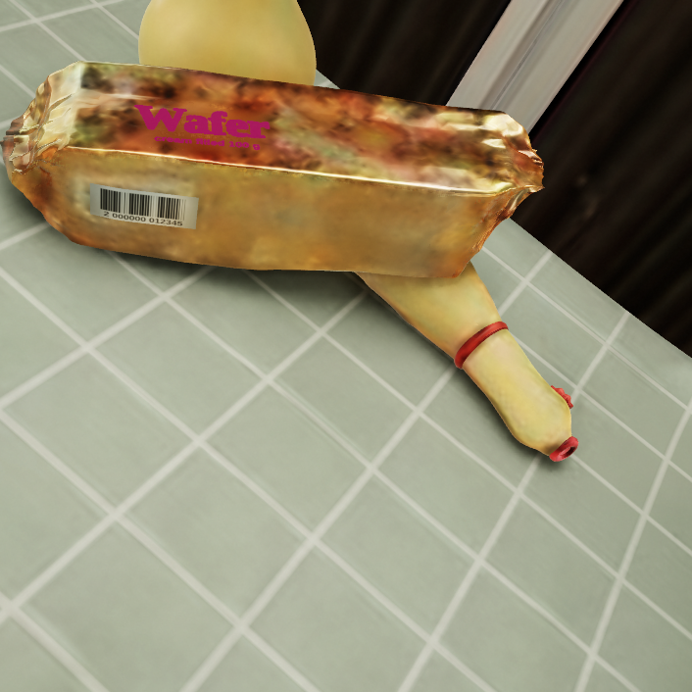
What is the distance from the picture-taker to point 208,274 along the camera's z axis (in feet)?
1.044

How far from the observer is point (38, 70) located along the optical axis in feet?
1.160

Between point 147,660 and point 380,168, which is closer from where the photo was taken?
point 147,660

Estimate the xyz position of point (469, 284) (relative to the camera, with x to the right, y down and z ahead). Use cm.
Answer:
(4.8, -2.4, 33.1)

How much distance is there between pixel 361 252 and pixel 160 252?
71 millimetres

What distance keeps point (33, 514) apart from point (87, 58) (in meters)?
0.223

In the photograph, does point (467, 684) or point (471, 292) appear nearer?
point (467, 684)

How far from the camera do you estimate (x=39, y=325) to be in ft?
0.891

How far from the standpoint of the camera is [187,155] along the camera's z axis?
10.90 inches

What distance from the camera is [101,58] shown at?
0.377 meters

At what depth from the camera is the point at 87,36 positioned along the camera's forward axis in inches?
15.07

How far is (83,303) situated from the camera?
28.5 centimetres

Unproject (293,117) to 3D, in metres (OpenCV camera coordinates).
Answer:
(-0.018, -0.080, 0.301)

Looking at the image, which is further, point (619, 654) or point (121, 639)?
point (619, 654)

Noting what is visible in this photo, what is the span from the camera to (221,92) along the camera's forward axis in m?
0.301

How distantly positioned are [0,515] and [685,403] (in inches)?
11.75

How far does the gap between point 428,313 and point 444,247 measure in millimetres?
31
